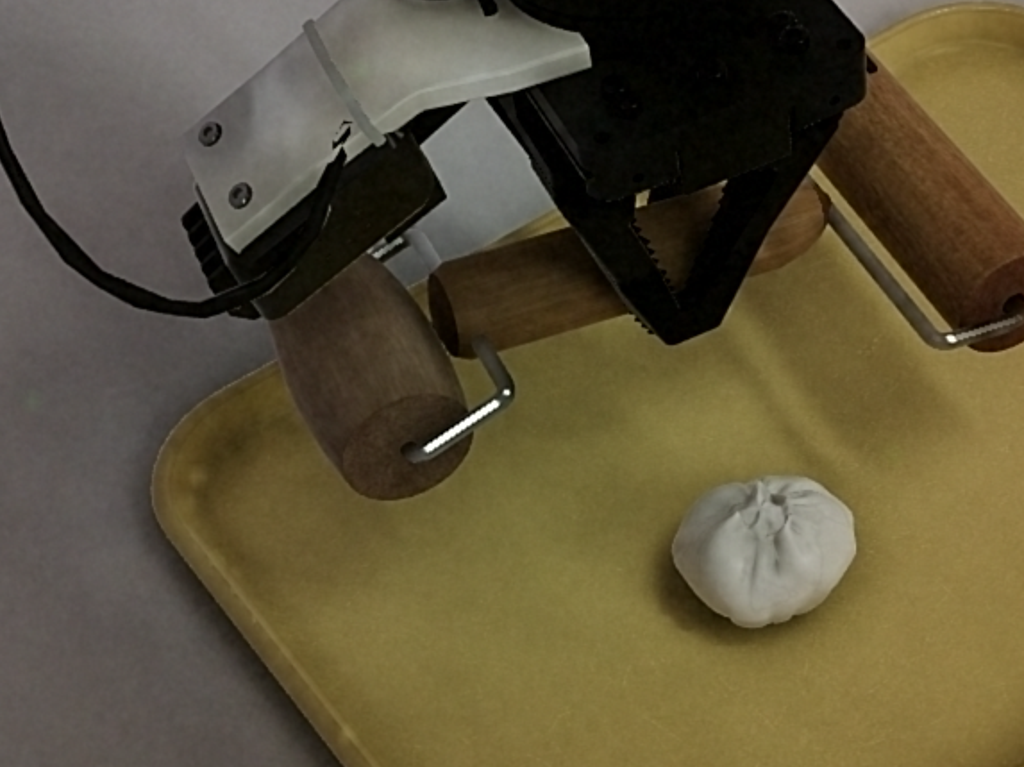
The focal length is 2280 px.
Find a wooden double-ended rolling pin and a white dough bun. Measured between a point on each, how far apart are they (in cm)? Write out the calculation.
Wooden double-ended rolling pin: at (397, 370), depth ≈ 51.8 cm
White dough bun: at (747, 546), depth ≈ 53.8 cm
Offset in the image plane ≈ 9.1 cm
Depth offset = 53.8 - 51.8 = 2.0 cm
Straight-line distance = √(offset in the image plane² + depth offset²) = √(9.1² + 2.0²) = 9.3 cm
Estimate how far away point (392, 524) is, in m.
0.583
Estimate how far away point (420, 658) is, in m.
0.554
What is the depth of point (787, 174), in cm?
51.1
